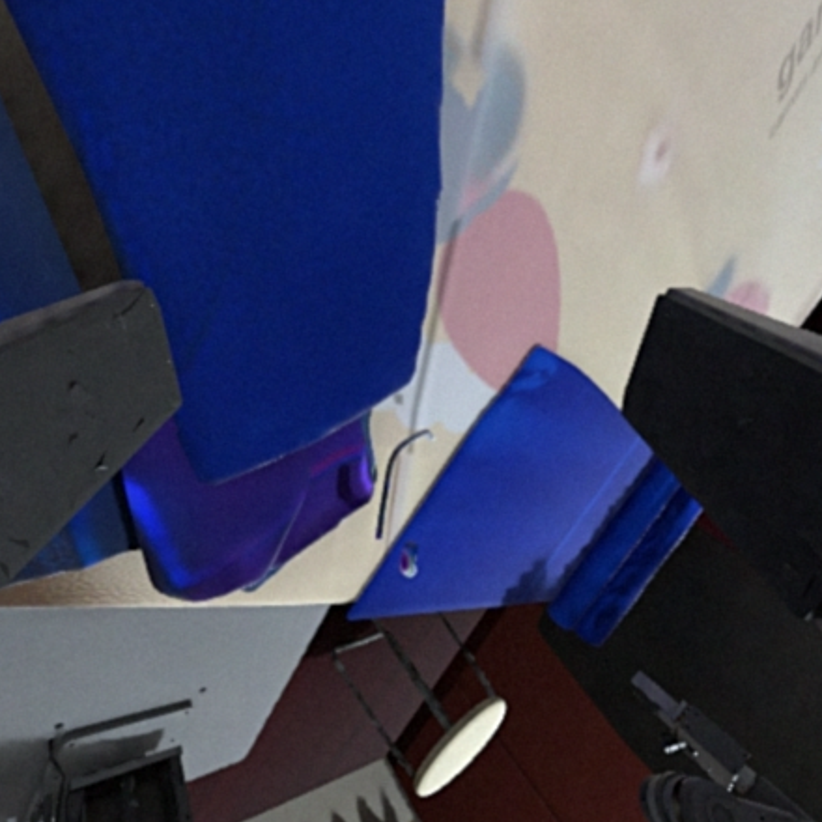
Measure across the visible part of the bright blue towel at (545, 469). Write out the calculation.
Actual size ≈ 29.7 cm
Edge pixels: (441, 610), (603, 392)
Apparent size = √((603 − 441)² + (610 − 392)²) = 272 px
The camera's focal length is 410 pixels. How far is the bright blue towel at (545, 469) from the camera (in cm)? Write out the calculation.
Distance from the camera = focal length × actual size ÷ apparent size = 410 × 29.7 ÷ 272 = 44.8 cm
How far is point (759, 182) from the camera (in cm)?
42.2
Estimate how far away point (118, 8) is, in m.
0.11
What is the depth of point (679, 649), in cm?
91.5
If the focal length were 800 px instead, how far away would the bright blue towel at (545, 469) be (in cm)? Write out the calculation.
Distance from the camera = focal length × actual size ÷ apparent size = 800 × 29.7 ÷ 272 = 87.4 cm
